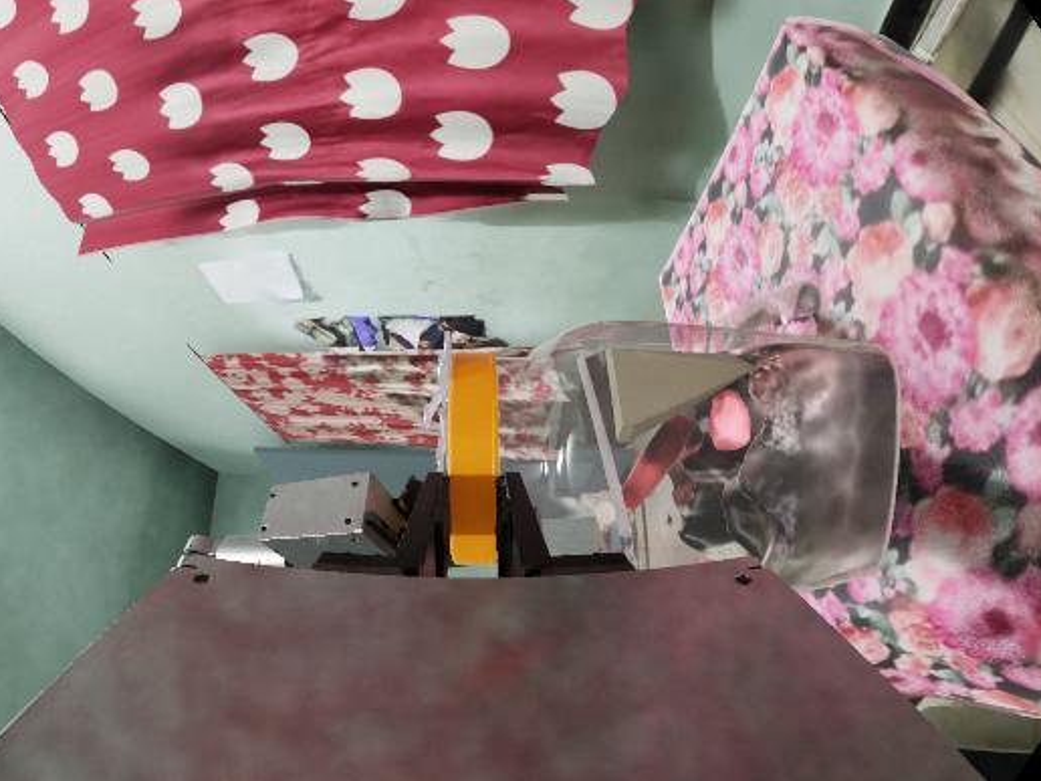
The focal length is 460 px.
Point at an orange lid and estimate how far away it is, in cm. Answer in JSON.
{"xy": [469, 507], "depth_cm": 18.7}
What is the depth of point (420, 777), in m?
0.043
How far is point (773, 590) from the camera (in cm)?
7.9
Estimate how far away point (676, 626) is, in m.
0.073
